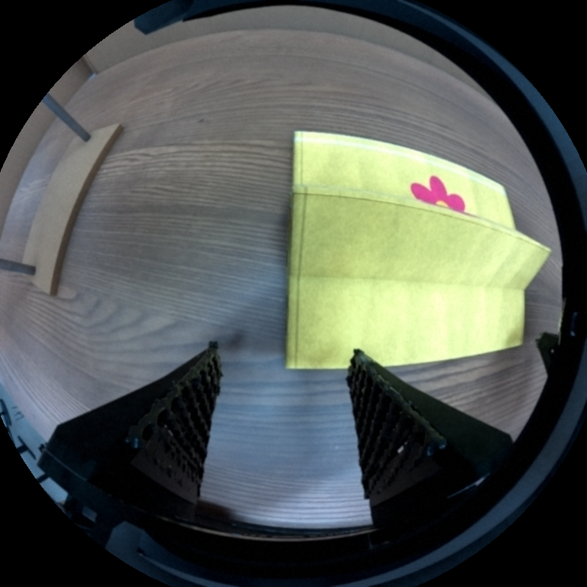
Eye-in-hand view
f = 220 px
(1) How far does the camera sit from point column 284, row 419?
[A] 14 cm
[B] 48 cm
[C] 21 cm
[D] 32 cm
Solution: [A]
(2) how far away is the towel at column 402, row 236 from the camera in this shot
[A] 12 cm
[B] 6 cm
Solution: [A]
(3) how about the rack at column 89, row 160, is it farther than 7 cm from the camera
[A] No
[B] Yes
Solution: [B]
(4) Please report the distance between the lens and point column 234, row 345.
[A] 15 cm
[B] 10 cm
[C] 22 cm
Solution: [A]
